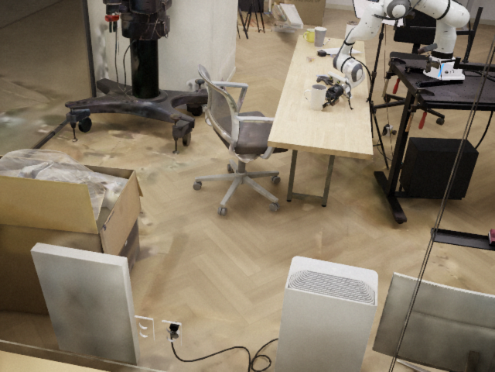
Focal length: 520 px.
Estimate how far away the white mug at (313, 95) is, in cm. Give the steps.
Real span ≈ 13.9 cm
Opposite edges: (311, 109), (316, 84)
Span in the image = √((316 - 311)² + (109 - 84)²) = 25 px
Distance from the camera = focal length × real span / span in the image = 520 × 13.9 / 25 = 289.1 cm
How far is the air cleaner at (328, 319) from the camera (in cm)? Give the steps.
Real span ≈ 33.6 cm
Opposite edges: (281, 313), (371, 325)
Span in the image = √((371 - 281)² + (325 - 313)²) = 91 px
Distance from the camera = focal length × real span / span in the image = 520 × 33.6 / 91 = 192.0 cm
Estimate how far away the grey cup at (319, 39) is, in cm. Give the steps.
Real span ≈ 15.6 cm
Opposite edges: (319, 47), (320, 27)
Span in the image = √((320 - 319)² + (47 - 27)²) = 20 px
Distance from the camera = focal length × real span / span in the image = 520 × 15.6 / 20 = 405.6 cm
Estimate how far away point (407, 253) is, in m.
2.95
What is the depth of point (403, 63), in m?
3.14
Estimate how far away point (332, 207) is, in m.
3.31
